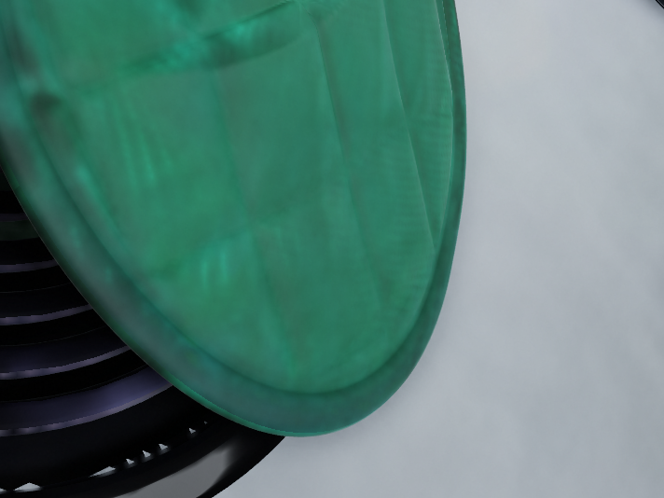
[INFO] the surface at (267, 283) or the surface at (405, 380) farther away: The surface at (405, 380).
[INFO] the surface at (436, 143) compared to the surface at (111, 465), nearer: The surface at (111, 465).
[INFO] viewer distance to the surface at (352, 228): 25 cm.
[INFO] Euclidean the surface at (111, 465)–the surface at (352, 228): 9 cm.
